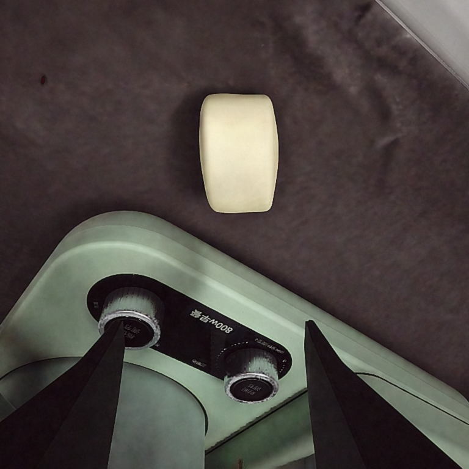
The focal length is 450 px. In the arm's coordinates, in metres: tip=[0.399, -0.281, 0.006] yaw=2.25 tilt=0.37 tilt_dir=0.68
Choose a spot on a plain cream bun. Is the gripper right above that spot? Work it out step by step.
Plain cream bun: at (252, 162)
Going straight down, the gripper lands at: (219, 208)
Error right in the image ≈ 0.016 m
Error up in the image ≈ 0.029 m
Image right, in the arm's axes = (cos(yaw), sin(yaw)) = (cos(2.25), sin(2.25)) = (-0.628, 0.778)
Image up, in the arm's axes = (-sin(yaw), cos(yaw)) = (-0.778, -0.628)
Move = error right × image right + error up × image up = 0.016 × (-0.628, 0.778) + 0.029 × (-0.778, -0.628) = (-0.033, -0.006) m
Target = tip + move = (0.399, -0.281) + (-0.033, -0.006) = (0.366, -0.287) m
Distance to move = √((-0.033)² + (-0.006)²) = 0.034 m
Lined up (within 0.02 m)? 0.034 ≥ 0.02, so no
